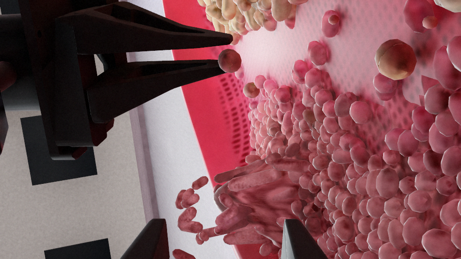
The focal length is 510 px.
Suppose you drive the end effector forward by 9cm. Would you still come up short of the spot at pixel column 339, row 243? Reply YES or NO.
YES
what sideways move puts the gripper in line with the spot at pixel column 327, row 20 in cm? No need to be exact.
right: 5
Left of the end effector or right of it, where's the spot at pixel column 91, row 99?
left
